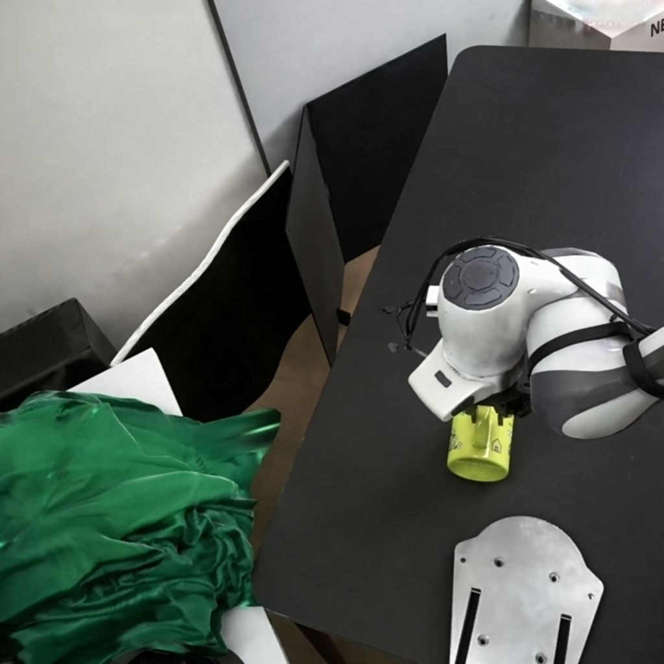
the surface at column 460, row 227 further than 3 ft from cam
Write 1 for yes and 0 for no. 1
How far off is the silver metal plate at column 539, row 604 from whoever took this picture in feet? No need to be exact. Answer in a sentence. I'd say 3 ft.
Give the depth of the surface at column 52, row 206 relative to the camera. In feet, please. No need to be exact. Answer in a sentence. It's about 5 ft away.
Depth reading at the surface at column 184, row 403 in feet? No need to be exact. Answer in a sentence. That's 6 ft.
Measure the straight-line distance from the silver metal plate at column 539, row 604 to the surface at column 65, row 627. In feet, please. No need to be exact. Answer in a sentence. The distance is about 2 ft.
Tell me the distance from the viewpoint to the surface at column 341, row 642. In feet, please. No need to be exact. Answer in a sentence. It's about 5 ft away.
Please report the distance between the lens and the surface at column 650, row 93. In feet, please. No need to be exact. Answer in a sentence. I'd say 5 ft.
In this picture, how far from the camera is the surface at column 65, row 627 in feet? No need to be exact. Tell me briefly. Approximately 3 ft.
